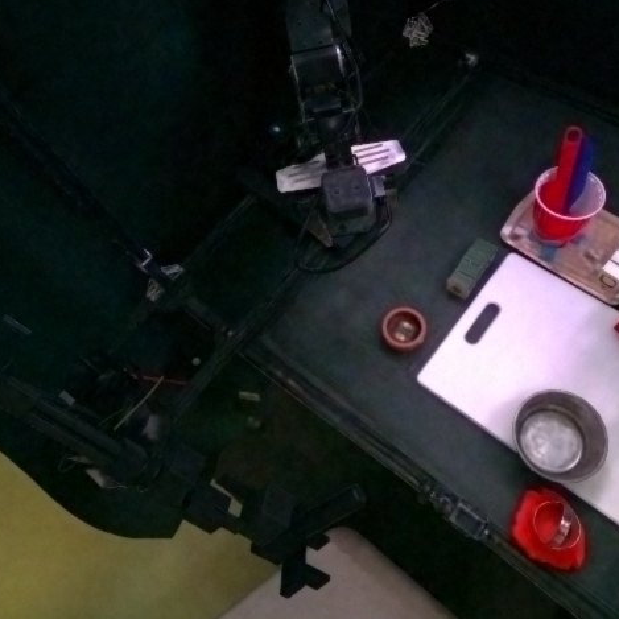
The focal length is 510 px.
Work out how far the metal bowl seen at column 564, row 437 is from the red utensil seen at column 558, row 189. Roughly 37.1 cm
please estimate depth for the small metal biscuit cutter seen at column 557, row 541 Roughly 59.1 cm
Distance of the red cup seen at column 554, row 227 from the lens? Roughly 75.2 cm
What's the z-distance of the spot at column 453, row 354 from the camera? Roughly 77.3 cm
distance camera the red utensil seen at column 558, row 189 Roughly 75.4 cm
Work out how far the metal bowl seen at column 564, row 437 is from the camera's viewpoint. Roughly 69.7 cm
